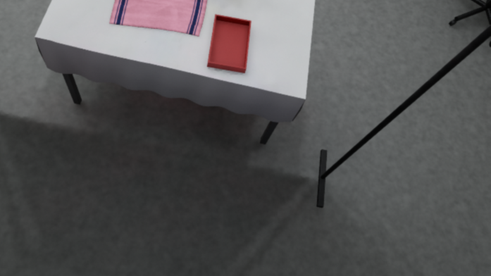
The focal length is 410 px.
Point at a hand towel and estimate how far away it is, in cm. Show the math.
Pixel: (139, 15)
Endpoints: (114, 4), (204, 17)
Span in pixels = sqrt((204 - 114)^2 + (17 - 4)^2) = 91 px
Real span: about 47.7 cm
Depth = focal length * real span / span in pixels = 410 * 47.7 / 91 = 214.9 cm
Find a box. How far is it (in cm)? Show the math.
Pixel: (222, 53)
Endpoints: (211, 40), (248, 46)
Span in pixels = sqrt((248 - 211)^2 + (46 - 40)^2) = 37 px
Real span: about 19.6 cm
Depth = focal length * real span / span in pixels = 410 * 19.6 / 37 = 217.2 cm
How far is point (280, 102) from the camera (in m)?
2.125
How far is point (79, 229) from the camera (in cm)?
237.5
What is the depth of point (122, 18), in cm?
212.3
